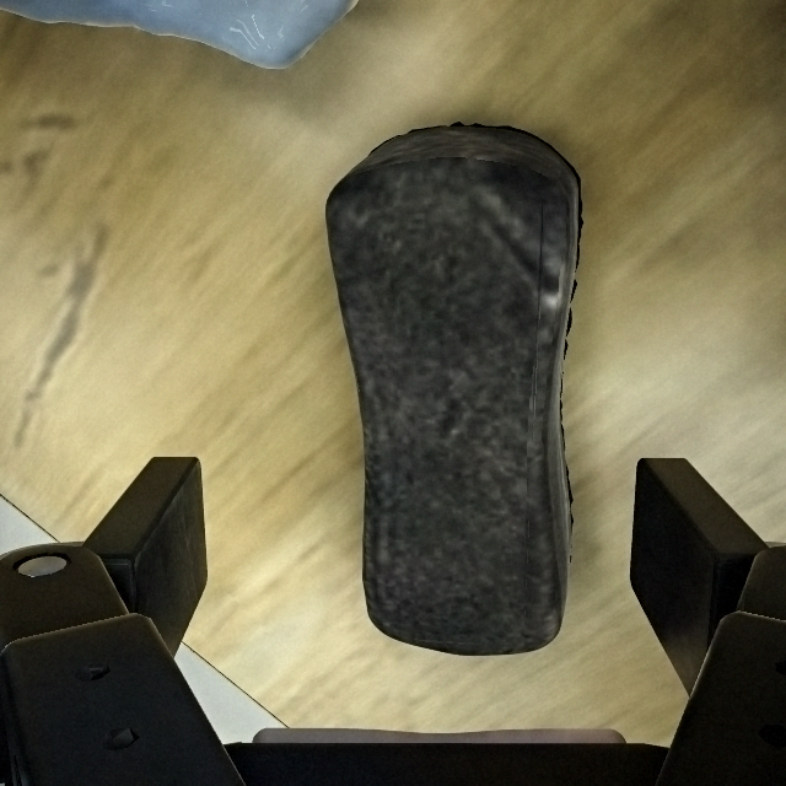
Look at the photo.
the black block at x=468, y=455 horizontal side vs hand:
right
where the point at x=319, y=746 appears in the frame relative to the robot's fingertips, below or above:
below
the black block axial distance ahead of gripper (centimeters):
5.8
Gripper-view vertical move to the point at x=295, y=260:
up
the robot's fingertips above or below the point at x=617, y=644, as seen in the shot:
above
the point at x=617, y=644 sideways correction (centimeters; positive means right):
6.0
